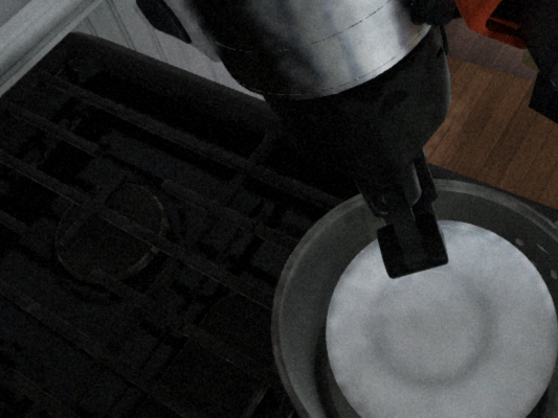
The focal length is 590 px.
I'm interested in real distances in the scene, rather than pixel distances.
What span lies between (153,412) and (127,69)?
0.357m

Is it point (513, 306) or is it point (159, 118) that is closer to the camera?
point (513, 306)

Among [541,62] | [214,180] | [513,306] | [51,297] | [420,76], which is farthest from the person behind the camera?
[214,180]

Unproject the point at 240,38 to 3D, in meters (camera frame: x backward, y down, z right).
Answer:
(-0.182, -0.053, -0.012)

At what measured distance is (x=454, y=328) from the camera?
378mm

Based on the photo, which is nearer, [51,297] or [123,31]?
[51,297]

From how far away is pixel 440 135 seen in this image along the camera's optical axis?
1728mm

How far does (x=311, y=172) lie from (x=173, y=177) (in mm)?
156

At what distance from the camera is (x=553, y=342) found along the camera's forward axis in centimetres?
33.7

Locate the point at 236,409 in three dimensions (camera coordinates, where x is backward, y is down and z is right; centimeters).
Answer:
(-45.8, 15.6, -3.3)

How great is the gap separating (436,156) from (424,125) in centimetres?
151.7

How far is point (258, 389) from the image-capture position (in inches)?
18.48

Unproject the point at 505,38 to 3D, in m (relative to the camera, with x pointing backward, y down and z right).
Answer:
(-0.198, -0.058, 0.077)

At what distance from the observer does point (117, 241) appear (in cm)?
56.3

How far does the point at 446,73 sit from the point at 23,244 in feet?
1.682

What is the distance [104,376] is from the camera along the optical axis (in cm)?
52.2

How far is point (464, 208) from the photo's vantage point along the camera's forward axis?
15.41 inches

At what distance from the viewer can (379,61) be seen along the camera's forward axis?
0.615 feet

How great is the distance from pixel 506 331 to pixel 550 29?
9.41 inches

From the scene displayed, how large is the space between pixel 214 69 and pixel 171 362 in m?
0.709

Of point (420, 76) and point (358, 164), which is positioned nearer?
point (420, 76)

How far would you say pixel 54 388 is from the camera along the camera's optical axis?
1.717ft

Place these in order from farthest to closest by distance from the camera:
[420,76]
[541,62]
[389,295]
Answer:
1. [389,295]
2. [420,76]
3. [541,62]
